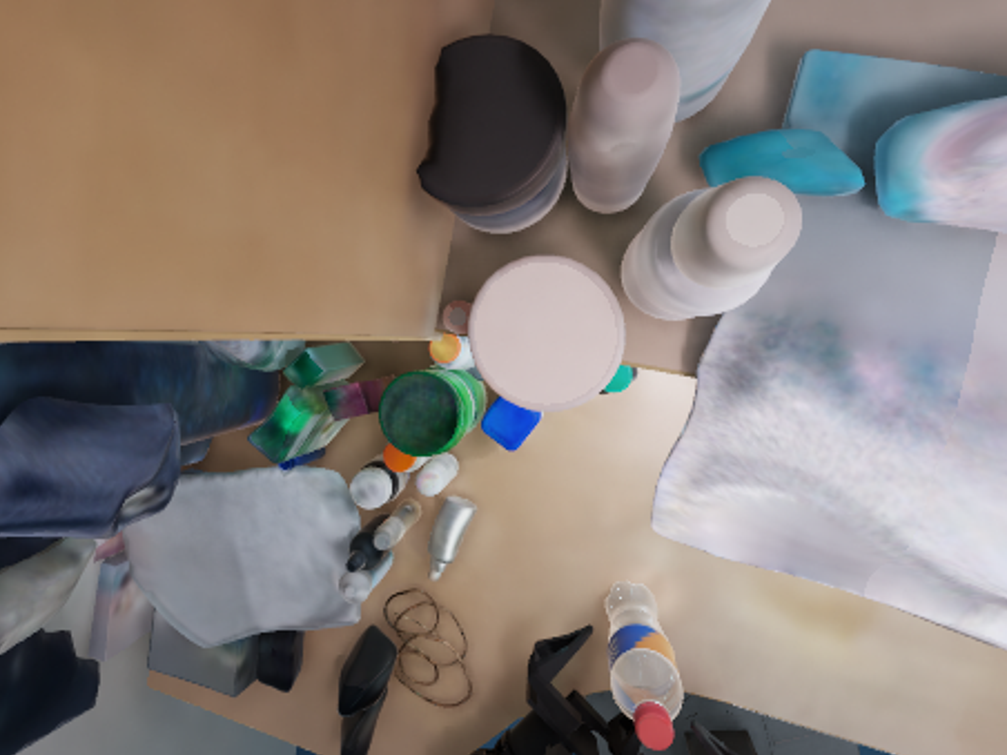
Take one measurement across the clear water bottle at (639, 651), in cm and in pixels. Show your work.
True size ≈ 6.5 cm
Opposite edges: (608, 659), (670, 645)
Size in pixels = √((670 − 608)² + (659 − 645)²) = 64 px
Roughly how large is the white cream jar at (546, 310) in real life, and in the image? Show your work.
True size ≈ 7.0 cm
Opposite edges: (546, 254), (546, 411)
Size in pixels = 411 − 254 = 157 px
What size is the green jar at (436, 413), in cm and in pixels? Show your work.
True size ≈ 10.7 cm
Opposite edges: (379, 413), (473, 413)
Size in pixels = 473 − 379 = 94 px
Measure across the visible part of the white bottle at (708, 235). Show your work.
True size ≈ 4.3 cm
Opposite edges: (696, 189), (728, 309)
Size in pixels = √((728 − 696)² + (309 − 189)²) = 124 px
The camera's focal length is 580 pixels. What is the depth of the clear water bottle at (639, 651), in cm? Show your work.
Depth = focal length × true size / size in pixels = 580 × 6.5 / 64 = 58.9 cm
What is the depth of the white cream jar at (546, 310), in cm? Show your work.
Depth = focal length × true size / size in pixels = 580 × 7.0 / 157 = 25.9 cm
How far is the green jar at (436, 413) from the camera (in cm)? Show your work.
Depth = focal length × true size / size in pixels = 580 × 10.7 / 94 = 66.0 cm
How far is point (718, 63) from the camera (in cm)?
23.3
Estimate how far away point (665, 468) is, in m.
0.301
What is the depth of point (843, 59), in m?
0.255
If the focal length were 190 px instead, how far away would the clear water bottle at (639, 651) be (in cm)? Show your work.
Depth = focal length × true size / size in pixels = 190 × 6.5 / 64 = 19.3 cm
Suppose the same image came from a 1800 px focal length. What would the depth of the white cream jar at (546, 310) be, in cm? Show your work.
Depth = focal length × true size / size in pixels = 1800 × 7.0 / 157 = 80.3 cm
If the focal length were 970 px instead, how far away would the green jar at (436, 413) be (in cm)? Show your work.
Depth = focal length × true size / size in pixels = 970 × 10.7 / 94 = 110.4 cm
